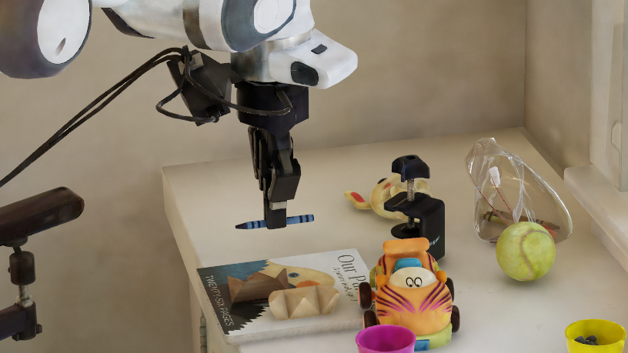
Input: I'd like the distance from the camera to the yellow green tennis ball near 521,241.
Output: 7.2 ft
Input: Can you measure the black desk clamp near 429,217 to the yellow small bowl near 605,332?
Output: 0.9 ft
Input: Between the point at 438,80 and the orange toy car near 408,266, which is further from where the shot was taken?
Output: the point at 438,80
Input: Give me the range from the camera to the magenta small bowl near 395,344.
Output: 6.8 ft
